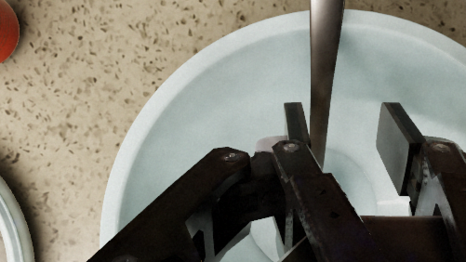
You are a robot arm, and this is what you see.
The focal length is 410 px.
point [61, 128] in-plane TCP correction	left by 15.2 centimeters, down by 3.4 centimeters
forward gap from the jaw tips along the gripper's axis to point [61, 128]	6.1 centimeters
